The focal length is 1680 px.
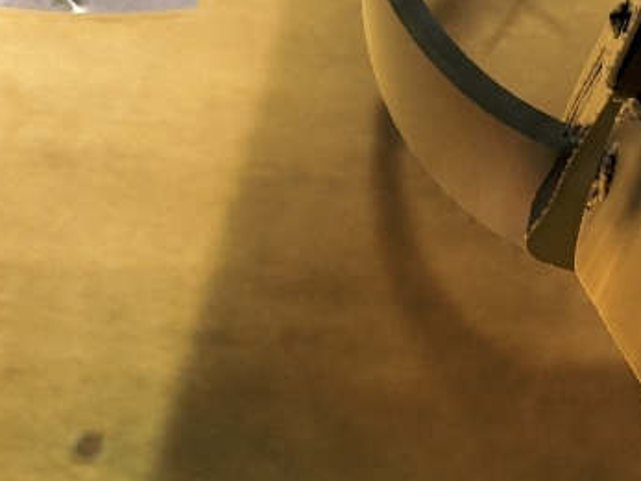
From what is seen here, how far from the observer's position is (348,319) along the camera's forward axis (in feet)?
0.679

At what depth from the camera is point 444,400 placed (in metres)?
0.201

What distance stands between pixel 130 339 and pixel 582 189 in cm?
7.2

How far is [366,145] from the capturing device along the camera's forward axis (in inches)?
8.63

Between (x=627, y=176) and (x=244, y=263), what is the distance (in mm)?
104

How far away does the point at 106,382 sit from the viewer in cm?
20.6

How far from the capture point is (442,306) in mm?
207

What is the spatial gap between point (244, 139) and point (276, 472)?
4.7cm

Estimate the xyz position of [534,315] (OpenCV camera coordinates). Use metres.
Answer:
(0.026, 0.009, 0.205)

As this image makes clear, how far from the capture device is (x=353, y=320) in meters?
0.207

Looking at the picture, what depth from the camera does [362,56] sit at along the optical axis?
0.742ft

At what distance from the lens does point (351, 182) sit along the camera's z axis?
8.53 inches

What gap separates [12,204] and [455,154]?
67 mm

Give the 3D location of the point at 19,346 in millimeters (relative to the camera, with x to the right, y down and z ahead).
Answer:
(-37, 13, 209)
